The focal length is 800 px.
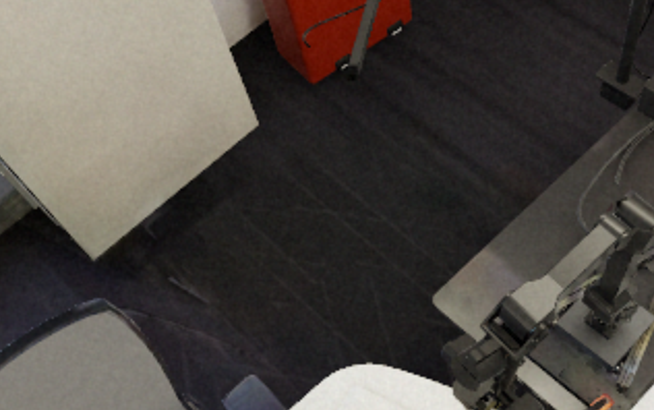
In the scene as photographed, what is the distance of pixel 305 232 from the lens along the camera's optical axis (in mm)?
2870

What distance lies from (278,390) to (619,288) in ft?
4.808

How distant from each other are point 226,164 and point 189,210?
0.229 metres

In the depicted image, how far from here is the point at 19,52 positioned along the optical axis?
2298 millimetres

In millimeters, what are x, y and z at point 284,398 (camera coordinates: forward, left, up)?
(2547, 135, -620)

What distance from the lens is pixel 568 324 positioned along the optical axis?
60.39 inches

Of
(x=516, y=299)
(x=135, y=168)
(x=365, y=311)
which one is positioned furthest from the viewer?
(x=135, y=168)

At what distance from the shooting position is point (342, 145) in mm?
3049

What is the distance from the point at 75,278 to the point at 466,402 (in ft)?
6.758

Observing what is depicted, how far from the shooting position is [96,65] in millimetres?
2492

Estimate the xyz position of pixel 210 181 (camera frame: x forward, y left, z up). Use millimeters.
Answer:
(3065, 429, 84)

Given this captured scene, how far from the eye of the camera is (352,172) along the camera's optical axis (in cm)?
297.5

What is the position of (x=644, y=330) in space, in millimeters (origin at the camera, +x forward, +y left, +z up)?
(1498, -622, -244)

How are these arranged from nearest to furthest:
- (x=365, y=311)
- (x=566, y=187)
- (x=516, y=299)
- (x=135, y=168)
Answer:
(x=516, y=299) → (x=566, y=187) → (x=365, y=311) → (x=135, y=168)

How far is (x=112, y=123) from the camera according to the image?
266.1 cm

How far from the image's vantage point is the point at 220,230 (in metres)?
2.937

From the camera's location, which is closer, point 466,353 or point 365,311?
point 466,353

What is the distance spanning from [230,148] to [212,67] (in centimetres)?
39.8

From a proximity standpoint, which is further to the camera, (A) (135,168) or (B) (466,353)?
(A) (135,168)

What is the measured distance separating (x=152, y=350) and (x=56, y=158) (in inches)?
40.86

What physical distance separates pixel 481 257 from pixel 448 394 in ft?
1.003

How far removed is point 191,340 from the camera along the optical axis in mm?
2718
